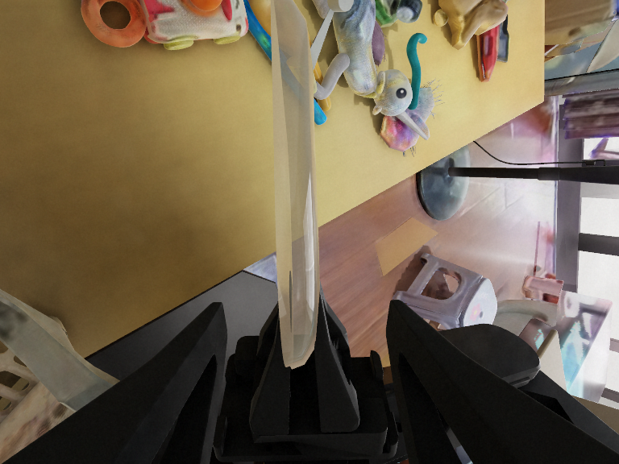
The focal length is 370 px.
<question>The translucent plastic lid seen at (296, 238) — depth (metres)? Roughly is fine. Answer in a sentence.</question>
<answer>It's roughly 0.11m from the lens.</answer>
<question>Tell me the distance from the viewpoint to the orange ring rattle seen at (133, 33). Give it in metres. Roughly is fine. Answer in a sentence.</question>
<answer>I'd estimate 0.27m.</answer>
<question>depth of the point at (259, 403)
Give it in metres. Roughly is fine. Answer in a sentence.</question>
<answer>The point at (259, 403) sits about 0.18m away.</answer>
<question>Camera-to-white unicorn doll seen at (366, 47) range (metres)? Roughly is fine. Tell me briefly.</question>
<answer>Roughly 0.41m.</answer>
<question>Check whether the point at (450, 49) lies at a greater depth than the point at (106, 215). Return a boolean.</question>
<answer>true</answer>
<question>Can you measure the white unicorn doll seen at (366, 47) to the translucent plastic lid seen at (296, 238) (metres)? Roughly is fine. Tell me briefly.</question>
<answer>Somewhere around 0.37m.</answer>
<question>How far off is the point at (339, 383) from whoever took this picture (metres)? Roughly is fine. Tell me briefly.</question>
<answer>Looks like 0.18m.</answer>
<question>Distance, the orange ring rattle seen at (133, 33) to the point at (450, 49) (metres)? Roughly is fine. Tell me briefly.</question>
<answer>roughly 0.51m</answer>
